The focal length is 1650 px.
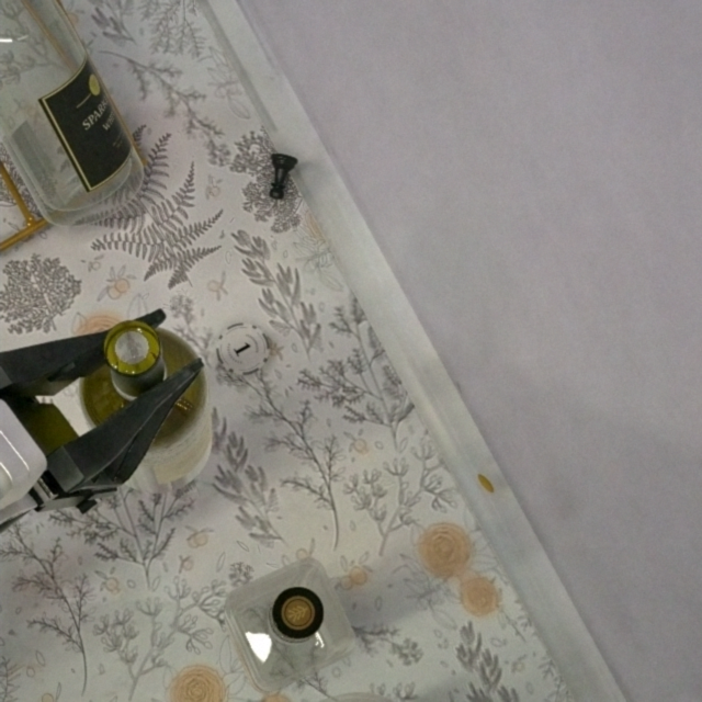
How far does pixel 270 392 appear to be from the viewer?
120.5 cm

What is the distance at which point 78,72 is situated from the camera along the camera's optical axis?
3.674 feet

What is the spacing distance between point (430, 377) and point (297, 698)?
0.254m

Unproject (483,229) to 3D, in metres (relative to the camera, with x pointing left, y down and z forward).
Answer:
(-0.079, -0.072, 0.982)

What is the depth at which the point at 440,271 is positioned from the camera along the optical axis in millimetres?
1116

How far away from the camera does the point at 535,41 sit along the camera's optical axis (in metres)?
0.769

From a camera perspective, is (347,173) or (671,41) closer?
(671,41)

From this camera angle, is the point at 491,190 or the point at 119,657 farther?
the point at 119,657

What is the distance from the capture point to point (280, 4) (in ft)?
3.895

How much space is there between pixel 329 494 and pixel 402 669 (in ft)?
0.442

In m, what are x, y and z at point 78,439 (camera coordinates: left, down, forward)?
(0.138, 0.045, 0.833)

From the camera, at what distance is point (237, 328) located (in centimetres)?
121.0

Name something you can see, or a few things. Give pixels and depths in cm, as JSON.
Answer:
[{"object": "gold wire rack", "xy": [12, 190], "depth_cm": 118.3}, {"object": "pale poker chip", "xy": [245, 346], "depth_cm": 120.7}]

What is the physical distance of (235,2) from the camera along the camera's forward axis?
1284 mm

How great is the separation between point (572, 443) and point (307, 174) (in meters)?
0.351

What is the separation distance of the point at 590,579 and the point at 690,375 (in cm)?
36.9

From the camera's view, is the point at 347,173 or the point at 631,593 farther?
the point at 347,173

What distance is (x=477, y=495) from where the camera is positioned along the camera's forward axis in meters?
1.211
